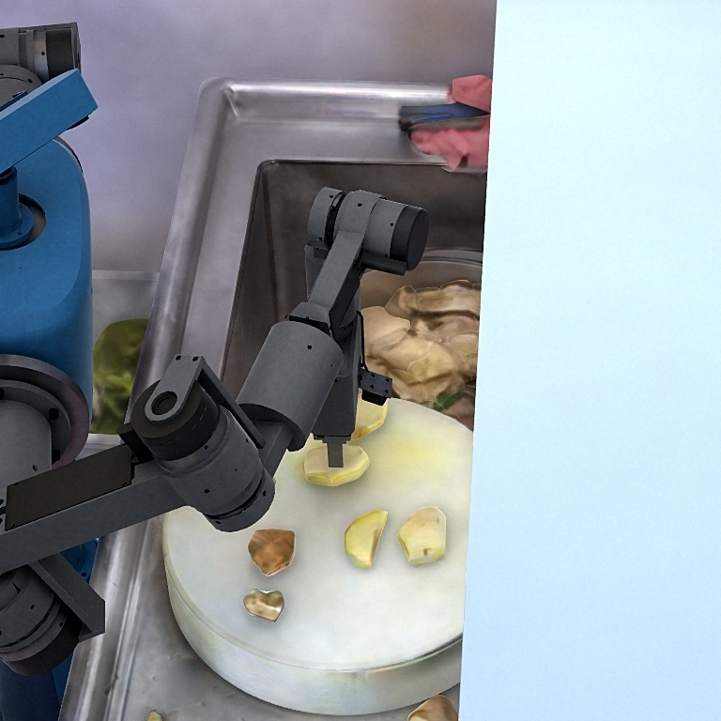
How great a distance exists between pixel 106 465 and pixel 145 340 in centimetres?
67.3

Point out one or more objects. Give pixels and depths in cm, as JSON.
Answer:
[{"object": "peeled yellow ginger chunk", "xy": [354, 539], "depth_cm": 205.2}, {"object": "pink cloth", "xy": [449, 138], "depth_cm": 263.8}]

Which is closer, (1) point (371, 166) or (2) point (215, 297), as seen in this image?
(2) point (215, 297)

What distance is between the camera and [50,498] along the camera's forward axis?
5.585 feet

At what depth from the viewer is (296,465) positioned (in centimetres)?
214.9

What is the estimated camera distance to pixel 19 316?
190.3 cm

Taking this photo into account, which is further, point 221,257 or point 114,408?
point 114,408

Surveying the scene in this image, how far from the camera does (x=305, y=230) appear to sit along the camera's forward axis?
2.719m

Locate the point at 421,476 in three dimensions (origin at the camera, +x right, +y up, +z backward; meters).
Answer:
(0.064, -0.122, -2.133)

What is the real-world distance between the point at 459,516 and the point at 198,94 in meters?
0.853

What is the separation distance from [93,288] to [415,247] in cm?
111.4

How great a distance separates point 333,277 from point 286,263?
0.942 m

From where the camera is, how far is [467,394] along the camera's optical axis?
98.13 inches

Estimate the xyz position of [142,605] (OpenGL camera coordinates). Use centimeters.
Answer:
(-22.9, -25.8, -212.1)

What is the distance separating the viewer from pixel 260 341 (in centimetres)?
267.6

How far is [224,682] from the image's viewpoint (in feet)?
6.720

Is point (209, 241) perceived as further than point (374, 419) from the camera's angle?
Yes

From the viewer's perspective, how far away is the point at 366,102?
2688mm
